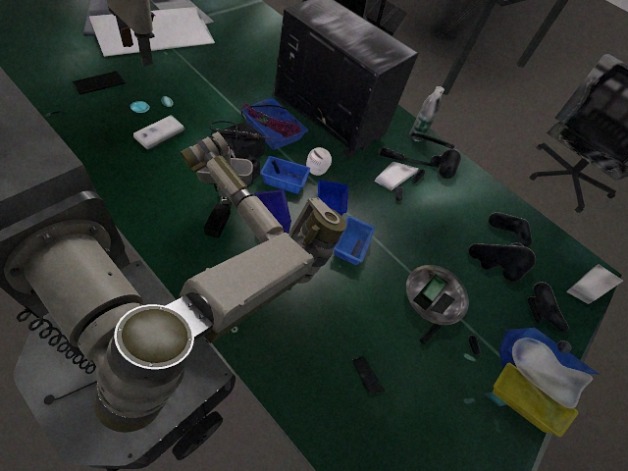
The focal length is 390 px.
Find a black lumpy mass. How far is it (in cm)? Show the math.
Location: (519, 261)
Edge pixels: (476, 243), (529, 270)
Apparent size = √((529 − 476)² + (270 − 243)²) = 59 px
Real size ≈ 17.7 cm
Depth = focal length × real size ÷ apparent size = 390 × 17.7 ÷ 59 = 117.0 cm
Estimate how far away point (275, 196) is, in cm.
120.4
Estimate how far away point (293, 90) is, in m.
1.437
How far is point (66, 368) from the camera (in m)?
1.239
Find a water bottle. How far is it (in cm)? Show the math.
Location: (428, 109)
Edge pixels: (414, 140), (441, 86)
Apparent size = √((441 − 414)² + (140 − 86)²) = 60 px
Real size ≈ 22.2 cm
Depth = focal length × real size ÷ apparent size = 390 × 22.2 ÷ 60 = 144.3 cm
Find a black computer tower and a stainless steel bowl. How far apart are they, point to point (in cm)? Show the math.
Black computer tower: pixel (352, 74), depth ≈ 119.8 cm
Stainless steel bowl: pixel (459, 293), depth ≈ 116.9 cm
Difference in the image plane ≈ 73.8 cm
Depth difference = 119.8 − 116.9 = 2.9 cm
Distance = √(difference in the image plane² + depth difference²) = √(73.8² + 2.9²) = 73.9 cm
